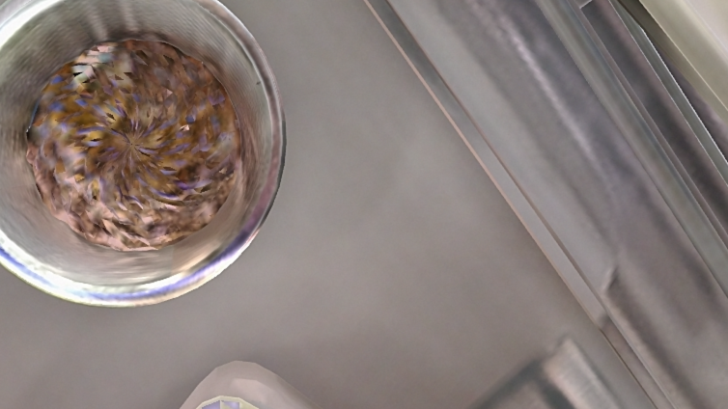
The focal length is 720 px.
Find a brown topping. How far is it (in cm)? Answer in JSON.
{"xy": [141, 115], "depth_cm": 20.0}
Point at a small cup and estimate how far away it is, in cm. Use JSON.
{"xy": [36, 52], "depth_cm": 18.8}
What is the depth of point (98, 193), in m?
0.20
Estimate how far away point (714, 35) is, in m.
0.13
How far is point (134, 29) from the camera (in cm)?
19.7
